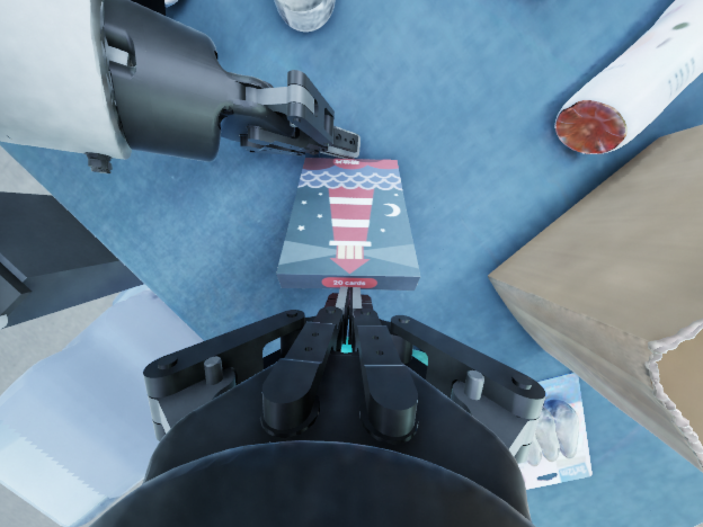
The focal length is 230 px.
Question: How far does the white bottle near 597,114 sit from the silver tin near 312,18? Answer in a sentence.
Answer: Measured in 3D, the distance from the silver tin near 312,18 to the white bottle near 597,114 is 26.3 cm.

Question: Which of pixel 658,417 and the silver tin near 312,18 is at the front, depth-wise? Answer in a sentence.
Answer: In the depth comparison of pixel 658,417 and the silver tin near 312,18, the closer one is pixel 658,417.

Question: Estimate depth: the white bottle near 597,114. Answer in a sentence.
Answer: Looking through the camera, the white bottle near 597,114 is about 18.9 cm away.

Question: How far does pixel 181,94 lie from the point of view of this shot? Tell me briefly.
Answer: The image puts pixel 181,94 at a depth of 12.3 cm.

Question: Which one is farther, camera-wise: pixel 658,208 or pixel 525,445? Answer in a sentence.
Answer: Between pixel 658,208 and pixel 525,445, the more distant from the lens is pixel 658,208.

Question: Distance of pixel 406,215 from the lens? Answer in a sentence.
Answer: Relative to the camera, pixel 406,215 sits at a depth of 18.3 cm.

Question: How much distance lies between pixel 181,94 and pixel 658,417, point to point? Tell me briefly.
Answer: The distance of pixel 181,94 from pixel 658,417 is about 33.3 cm.

